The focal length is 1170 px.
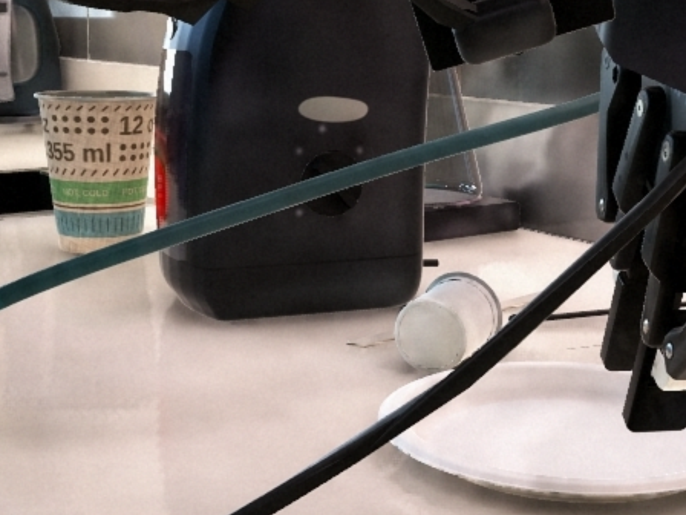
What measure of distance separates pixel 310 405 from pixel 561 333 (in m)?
0.19

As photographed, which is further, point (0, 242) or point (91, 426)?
point (0, 242)

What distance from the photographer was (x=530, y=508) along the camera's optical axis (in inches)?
16.61

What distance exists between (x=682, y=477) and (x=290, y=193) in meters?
0.20

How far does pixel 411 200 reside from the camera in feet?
2.27

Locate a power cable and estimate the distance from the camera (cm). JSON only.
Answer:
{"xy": [267, 203], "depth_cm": 50.2}

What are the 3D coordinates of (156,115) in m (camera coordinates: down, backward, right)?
(-0.083, -0.694, -0.108)

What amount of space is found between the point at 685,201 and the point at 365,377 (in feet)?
0.92

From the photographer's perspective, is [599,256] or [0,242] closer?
[599,256]

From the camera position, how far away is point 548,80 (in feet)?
3.16

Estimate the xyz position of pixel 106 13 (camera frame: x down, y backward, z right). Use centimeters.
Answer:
(-33.7, -163.8, -32.5)

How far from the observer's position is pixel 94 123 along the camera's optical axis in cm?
82.9

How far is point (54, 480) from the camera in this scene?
0.45m

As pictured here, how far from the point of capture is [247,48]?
635mm

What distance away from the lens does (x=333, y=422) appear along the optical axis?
0.51 meters

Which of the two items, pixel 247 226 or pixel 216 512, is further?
pixel 247 226

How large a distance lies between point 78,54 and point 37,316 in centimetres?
111.3

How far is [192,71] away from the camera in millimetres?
646
